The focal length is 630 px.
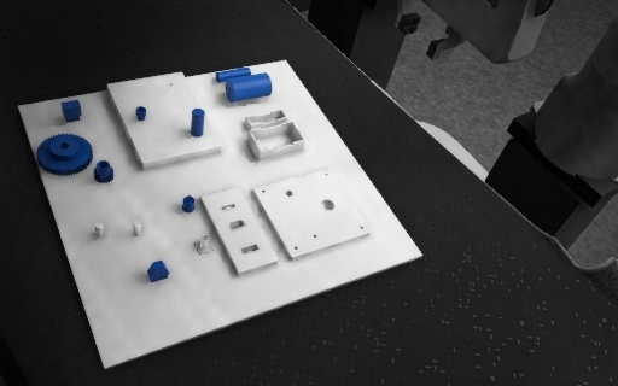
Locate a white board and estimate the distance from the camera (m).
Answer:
[268,158], 0.824 m

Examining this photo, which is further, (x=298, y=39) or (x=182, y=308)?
(x=298, y=39)

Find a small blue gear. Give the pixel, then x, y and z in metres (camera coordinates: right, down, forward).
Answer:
(104, 169), at (-0.238, -0.027, 0.736)

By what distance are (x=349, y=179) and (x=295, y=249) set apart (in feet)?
0.472

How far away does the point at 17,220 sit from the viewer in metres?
0.698

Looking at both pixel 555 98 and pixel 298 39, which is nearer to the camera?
pixel 555 98

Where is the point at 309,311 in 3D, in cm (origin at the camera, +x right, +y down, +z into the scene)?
(0.1, 13.0, 69.4)

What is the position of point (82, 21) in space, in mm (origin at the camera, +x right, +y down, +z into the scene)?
(-338, -257, 946)

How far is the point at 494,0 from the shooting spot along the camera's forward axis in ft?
1.667

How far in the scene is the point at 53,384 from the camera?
23.29 inches

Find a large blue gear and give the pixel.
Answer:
[68,159]

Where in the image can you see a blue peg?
(198, 116)

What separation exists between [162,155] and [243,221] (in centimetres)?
13.5

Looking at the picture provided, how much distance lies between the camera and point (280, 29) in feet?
3.369

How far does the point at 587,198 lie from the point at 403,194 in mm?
273

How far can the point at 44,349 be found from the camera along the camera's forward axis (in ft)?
2.002

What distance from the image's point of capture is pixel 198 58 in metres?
0.941

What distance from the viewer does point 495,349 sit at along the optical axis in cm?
70.8

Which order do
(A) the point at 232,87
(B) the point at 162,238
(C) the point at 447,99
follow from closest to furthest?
(B) the point at 162,238, (A) the point at 232,87, (C) the point at 447,99

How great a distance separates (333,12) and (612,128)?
562 millimetres

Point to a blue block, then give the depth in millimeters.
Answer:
(153, 273), 660 millimeters

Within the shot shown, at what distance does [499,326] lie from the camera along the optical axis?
28.69 inches

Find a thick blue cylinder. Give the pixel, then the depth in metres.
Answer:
[243, 86], 0.863 metres
